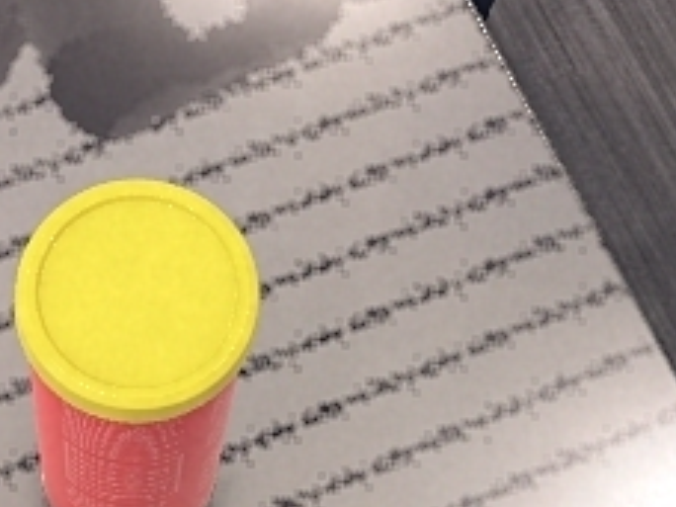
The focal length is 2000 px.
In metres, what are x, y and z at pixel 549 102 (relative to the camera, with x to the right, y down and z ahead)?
(0.184, -0.131, 1.744)

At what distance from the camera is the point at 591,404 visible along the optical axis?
2.653ft

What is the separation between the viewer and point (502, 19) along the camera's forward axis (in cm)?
176.7

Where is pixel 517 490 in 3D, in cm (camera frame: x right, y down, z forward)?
(7.0, 9.3, 79.3)

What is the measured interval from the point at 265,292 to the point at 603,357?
139 mm

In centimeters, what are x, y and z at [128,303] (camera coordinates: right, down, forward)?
(-6.0, 1.5, 57.9)

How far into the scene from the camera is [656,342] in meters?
0.821

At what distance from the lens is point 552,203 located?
2.745 ft

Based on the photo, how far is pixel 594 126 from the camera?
1.741m

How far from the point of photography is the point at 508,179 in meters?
0.838

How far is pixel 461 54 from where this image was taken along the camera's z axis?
85.6cm

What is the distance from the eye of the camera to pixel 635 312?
2.703ft

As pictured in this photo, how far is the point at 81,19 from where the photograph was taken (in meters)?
0.842
